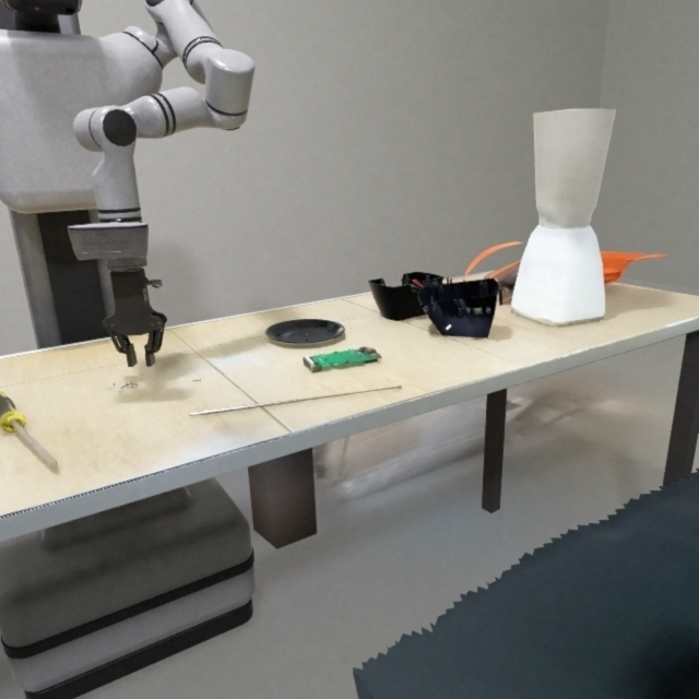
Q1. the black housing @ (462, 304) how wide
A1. Approx. 0.124 metres

